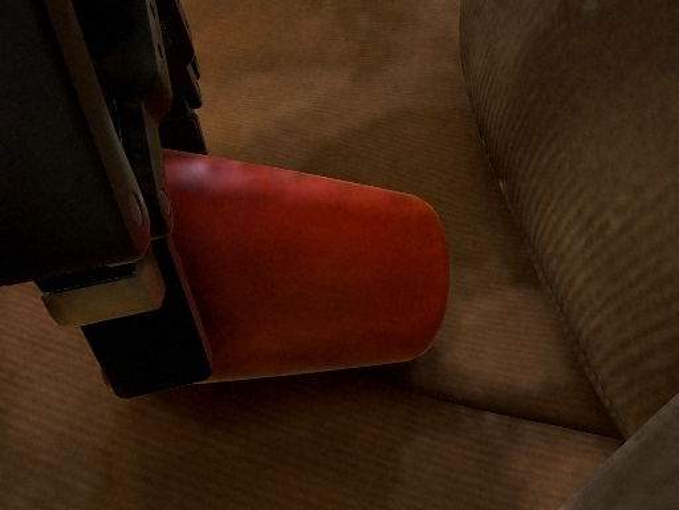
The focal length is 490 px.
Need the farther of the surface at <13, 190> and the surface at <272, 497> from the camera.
surface at <272, 497>
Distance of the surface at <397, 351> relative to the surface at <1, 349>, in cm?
13.2
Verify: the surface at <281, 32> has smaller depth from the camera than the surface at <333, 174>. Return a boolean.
false
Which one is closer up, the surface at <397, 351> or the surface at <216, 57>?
surface at <397, 351>
